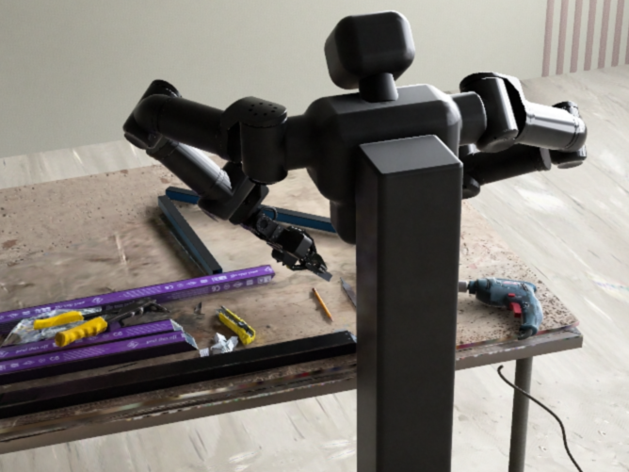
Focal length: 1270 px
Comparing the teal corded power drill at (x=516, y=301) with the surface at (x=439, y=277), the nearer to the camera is the surface at (x=439, y=277).
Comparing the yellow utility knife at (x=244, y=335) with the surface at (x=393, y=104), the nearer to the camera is the surface at (x=393, y=104).
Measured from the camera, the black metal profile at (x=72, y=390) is 2.59 meters away.
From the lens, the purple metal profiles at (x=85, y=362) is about 2.70 meters away.
